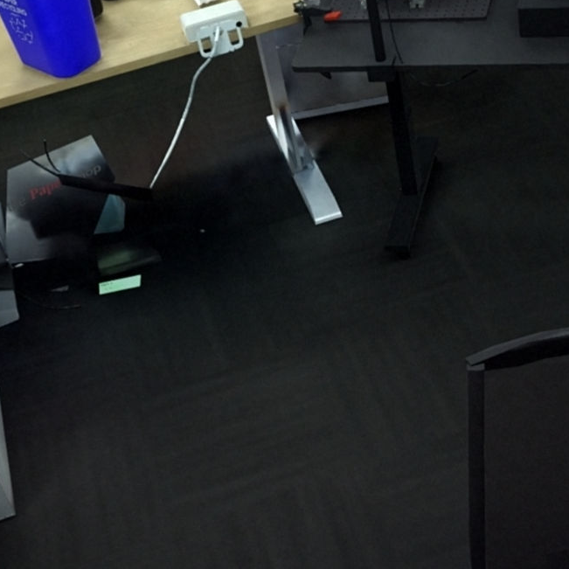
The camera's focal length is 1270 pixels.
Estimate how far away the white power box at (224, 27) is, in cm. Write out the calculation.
Real span ≈ 17.3 cm
Edges: (187, 38), (247, 21)
Span in pixels = sqrt((247 - 187)^2 + (38 - 21)^2) = 62 px
Distance = focal length * real span / span in pixels = 1270 * 17.3 / 62 = 354.4 cm
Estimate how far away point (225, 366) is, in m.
3.58
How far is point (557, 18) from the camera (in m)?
3.28
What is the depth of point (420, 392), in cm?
339.8
